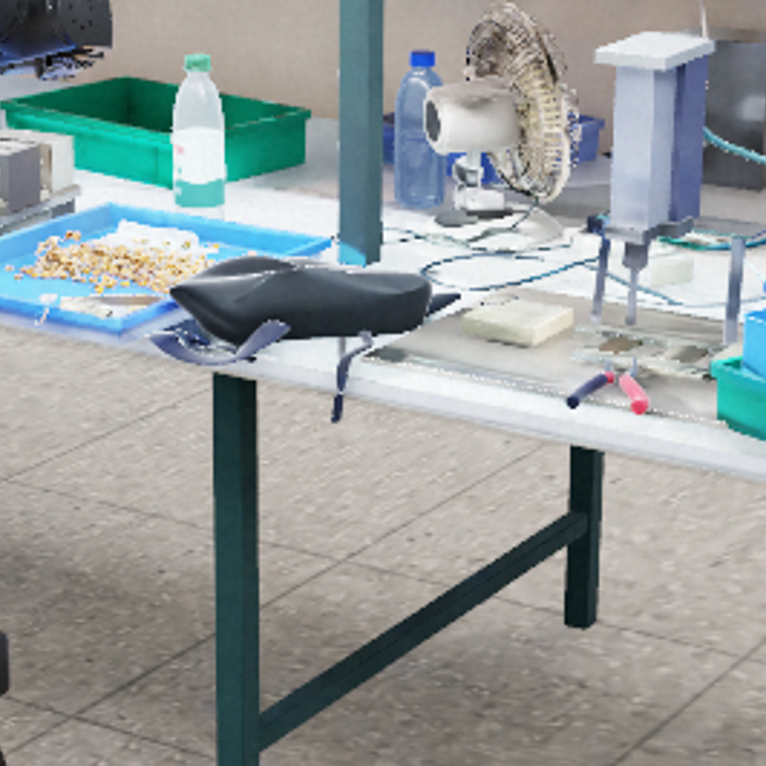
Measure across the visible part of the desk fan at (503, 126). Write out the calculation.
True size: about 19.7 cm
Endpoints: (423, 124), (578, 128)
Apparent size = sqrt((578 - 423)^2 + (128 - 124)^2) = 155 px
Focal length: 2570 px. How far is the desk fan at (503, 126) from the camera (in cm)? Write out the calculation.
Distance from the camera = focal length * true size / apparent size = 2570 * 19.7 / 155 = 326.6 cm
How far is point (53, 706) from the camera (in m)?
3.65
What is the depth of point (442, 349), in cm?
277.8
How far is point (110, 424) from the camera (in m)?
4.82
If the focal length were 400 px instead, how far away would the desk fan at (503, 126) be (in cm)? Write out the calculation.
Distance from the camera = focal length * true size / apparent size = 400 * 19.7 / 155 = 50.8 cm
